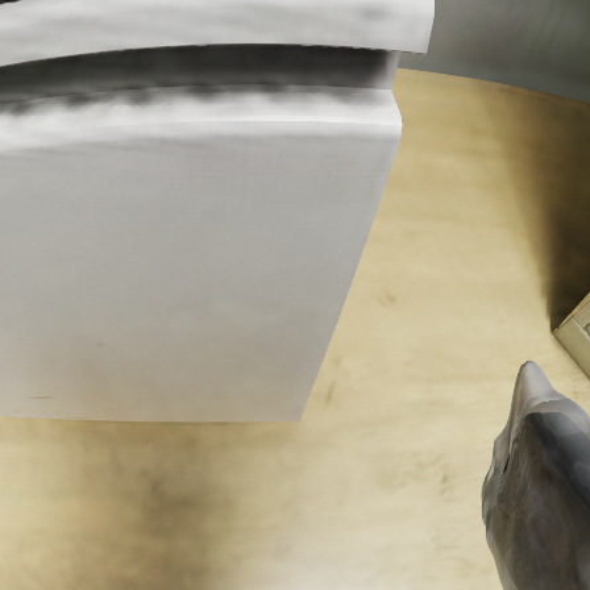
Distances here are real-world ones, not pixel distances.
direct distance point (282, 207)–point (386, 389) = 303 mm.
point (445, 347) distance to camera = 437 mm.
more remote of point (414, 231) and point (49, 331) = Point (414, 231).
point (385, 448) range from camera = 389 mm.
